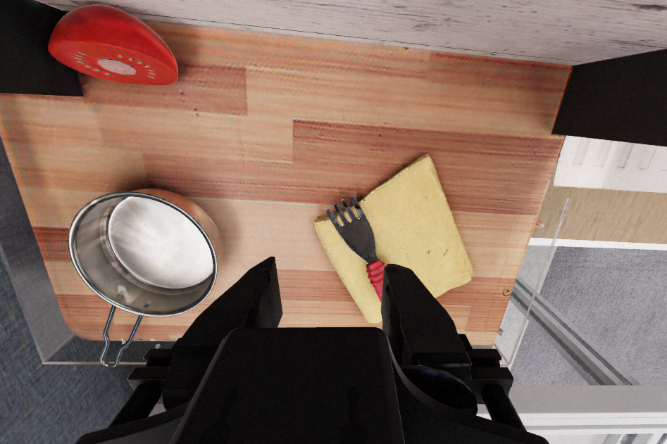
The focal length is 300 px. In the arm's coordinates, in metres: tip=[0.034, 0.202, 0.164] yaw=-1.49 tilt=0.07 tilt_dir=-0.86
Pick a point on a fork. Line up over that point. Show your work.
Fork: at (361, 246)
Spot straight below the gripper: (330, 203)
Offset right in the image ~ 0.024 m
Offset up in the image ~ -0.034 m
Image right, in the arm's axes = (cos(yaw), sin(yaw)) = (cos(-1.49), sin(-1.49)) = (0.081, -0.997)
Image up, in the arm's axes = (-sin(yaw), cos(yaw)) = (0.997, 0.081)
Move = offset right * image right + offset up * image up = 0.024 * (0.081, -0.997) + (-0.034) * (0.997, 0.081) = (-0.032, -0.027) m
Goal = tip + move = (0.034, 0.202) + (-0.032, -0.027) = (0.002, 0.175) m
Length of the move = sqrt((-0.032)**2 + (-0.027)**2) = 0.042 m
Lined up before moving (within 0.02 m)? 0.042 >= 0.02, so no
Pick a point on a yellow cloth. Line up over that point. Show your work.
Yellow cloth: at (405, 199)
Spot straight below the gripper: (330, 203)
Offset right in the image ~ 0.058 m
Offset up in the image ~ 0.004 m
Image right, in the arm's axes = (cos(yaw), sin(yaw)) = (cos(-1.49), sin(-1.49)) = (0.081, -0.997)
Image up, in the arm's axes = (-sin(yaw), cos(yaw)) = (0.997, 0.081)
Move = offset right * image right + offset up * image up = 0.058 * (0.081, -0.997) + 0.004 * (0.997, 0.081) = (0.009, -0.058) m
Goal = tip + move = (0.034, 0.202) + (0.009, -0.058) = (0.043, 0.144) m
Length of the move = sqrt(0.009**2 + (-0.058)**2) = 0.059 m
Lined up before moving (within 0.02 m)? 0.059 >= 0.02, so no
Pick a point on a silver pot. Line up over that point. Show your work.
Silver pot: at (125, 265)
Spot straight below the gripper: (330, 203)
Offset right in the image ~ -0.169 m
Offset up in the image ~ -0.050 m
Image right, in the arm's axes = (cos(yaw), sin(yaw)) = (cos(-1.49), sin(-1.49)) = (0.081, -0.997)
Image up, in the arm's axes = (-sin(yaw), cos(yaw)) = (0.997, 0.081)
Move = offset right * image right + offset up * image up = -0.169 * (0.081, -0.997) + (-0.050) * (0.997, 0.081) = (-0.064, 0.164) m
Goal = tip + move = (0.034, 0.202) + (-0.064, 0.164) = (-0.030, 0.366) m
Length of the move = sqrt((-0.064)**2 + 0.164**2) = 0.176 m
Lined up before moving (within 0.02 m)? 0.176 >= 0.02, so no
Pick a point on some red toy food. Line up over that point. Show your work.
Red toy food: at (86, 39)
Spot straight below the gripper: (330, 203)
Offset right in the image ~ -0.117 m
Offset up in the image ~ 0.101 m
Image right, in the arm's axes = (cos(yaw), sin(yaw)) = (cos(-1.49), sin(-1.49)) = (0.081, -0.997)
Image up, in the arm's axes = (-sin(yaw), cos(yaw)) = (0.997, 0.081)
Move = offset right * image right + offset up * image up = -0.117 * (0.081, -0.997) + 0.101 * (0.997, 0.081) = (0.091, 0.125) m
Goal = tip + move = (0.034, 0.202) + (0.091, 0.125) = (0.125, 0.327) m
Length of the move = sqrt(0.091**2 + 0.125**2) = 0.155 m
Lined up before moving (within 0.02 m)? 0.155 >= 0.02, so no
